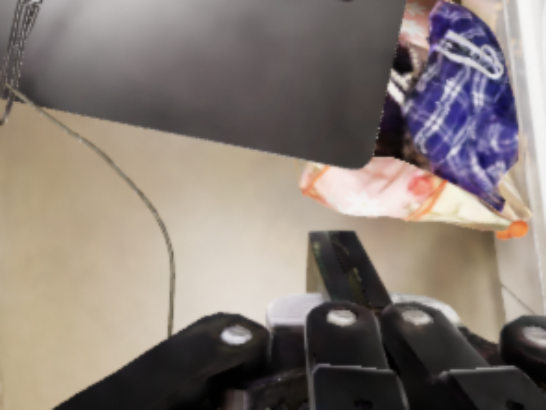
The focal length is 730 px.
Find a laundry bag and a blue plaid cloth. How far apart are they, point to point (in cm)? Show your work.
Laundry bag: at (367, 198), depth ≈ 142.2 cm
Blue plaid cloth: at (443, 109), depth ≈ 134.0 cm
Gap in the image plane ≈ 21.0 cm
Depth gap = 142.2 − 134.0 = 8.2 cm
Total distance = √(gap in the image plane² + depth gap²) = √(21.0² + 8.2²) = 22.5 cm
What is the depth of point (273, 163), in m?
1.704
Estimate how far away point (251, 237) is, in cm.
171.7
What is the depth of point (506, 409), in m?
0.093
